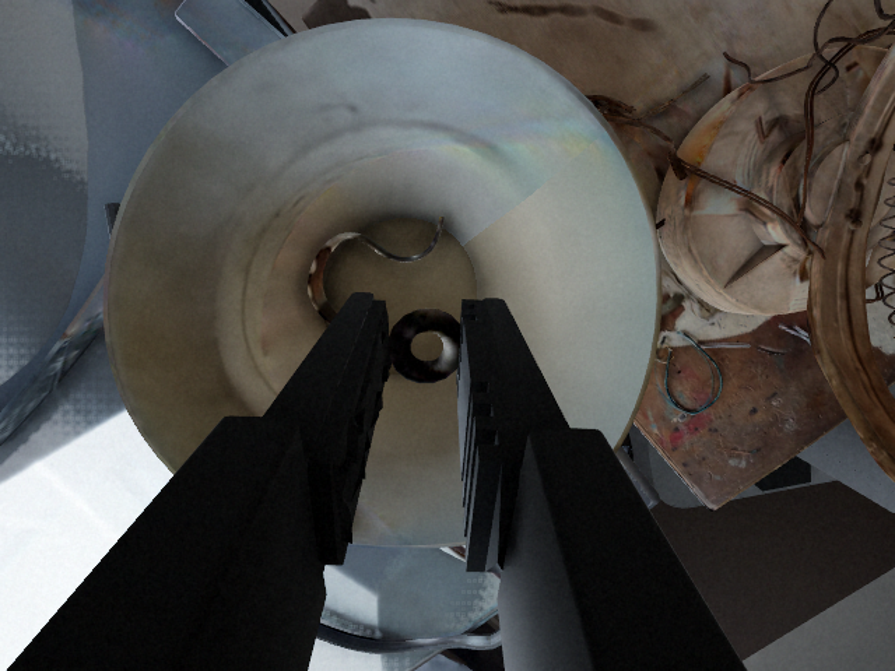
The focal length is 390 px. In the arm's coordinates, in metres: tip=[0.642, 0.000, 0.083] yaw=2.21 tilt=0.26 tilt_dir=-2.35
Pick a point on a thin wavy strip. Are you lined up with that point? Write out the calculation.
Thin wavy strip: pixel (326, 252)
Spot straight below the gripper: (443, 279)
Gap right in the picture ≈ -0.050 m
Gap up in the picture ≈ 0.010 m
Picture right, in the arm's axes = (cos(yaw), sin(yaw)) = (cos(2.21), sin(2.21)) = (-0.597, 0.803)
Picture up, in the arm's axes = (-sin(yaw), cos(yaw)) = (-0.803, -0.597)
Move = gap right * picture right + gap up * picture up = -0.050 * (-0.597, 0.803) + 0.010 * (-0.803, -0.597) = (0.022, -0.046) m
New position = tip + move = (0.642, 0.000) + (0.022, -0.046) = (0.664, -0.046) m
Distance to move = sqrt(0.022^2 + (-0.046)^2) = 0.051 m
Lined up (within 0.02 m)? 0.051 >= 0.02, so no
